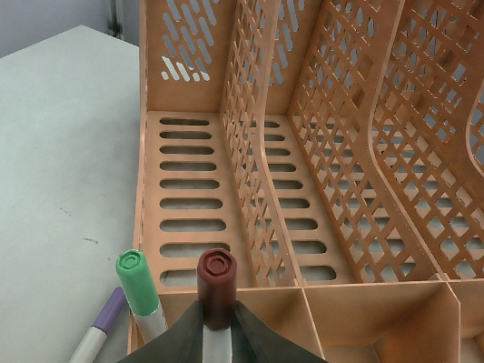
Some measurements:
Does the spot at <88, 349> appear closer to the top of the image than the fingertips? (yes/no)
no
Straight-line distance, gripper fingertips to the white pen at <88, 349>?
140 millimetres
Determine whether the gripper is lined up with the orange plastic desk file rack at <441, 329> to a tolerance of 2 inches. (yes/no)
no
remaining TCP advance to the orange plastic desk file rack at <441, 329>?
40 millimetres
